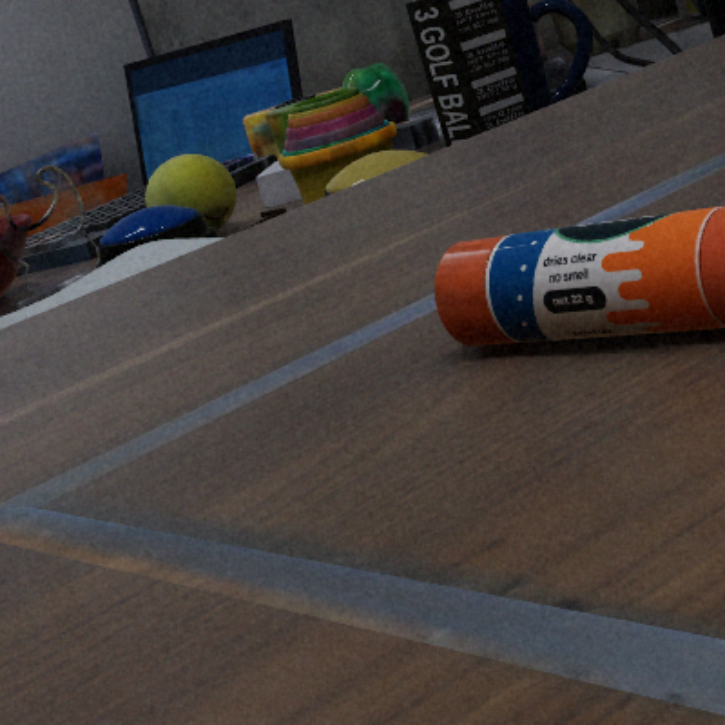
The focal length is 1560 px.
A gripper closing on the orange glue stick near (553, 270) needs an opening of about three centimetres.
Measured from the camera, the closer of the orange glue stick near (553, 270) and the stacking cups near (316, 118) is the orange glue stick.
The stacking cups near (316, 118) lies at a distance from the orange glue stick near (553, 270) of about seventy-two centimetres.
